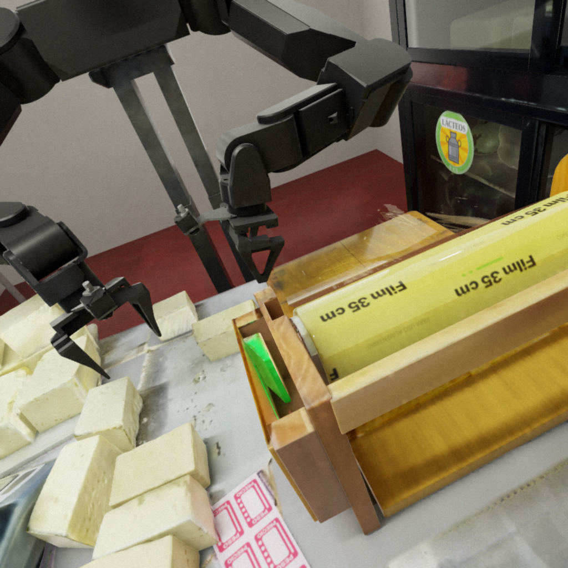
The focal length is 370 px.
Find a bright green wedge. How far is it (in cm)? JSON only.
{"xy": [258, 356], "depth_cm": 40.3}
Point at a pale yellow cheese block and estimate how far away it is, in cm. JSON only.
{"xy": [191, 522], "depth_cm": 38.4}
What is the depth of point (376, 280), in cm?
37.6
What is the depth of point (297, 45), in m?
0.641
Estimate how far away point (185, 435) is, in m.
0.474
